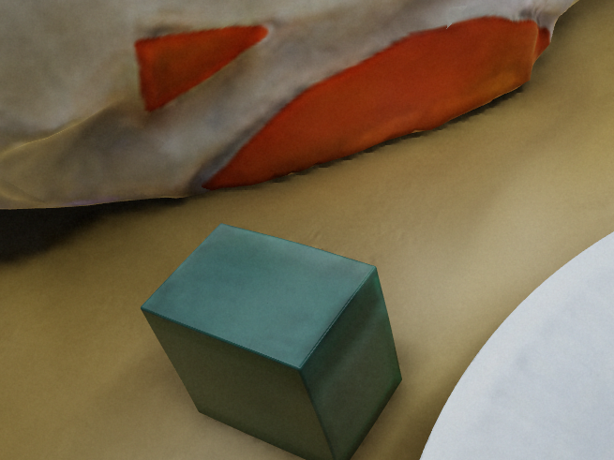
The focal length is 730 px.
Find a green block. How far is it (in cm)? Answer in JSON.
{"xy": [275, 331], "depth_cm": 13.4}
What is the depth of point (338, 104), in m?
0.223
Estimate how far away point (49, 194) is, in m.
0.214
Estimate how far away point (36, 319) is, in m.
0.201
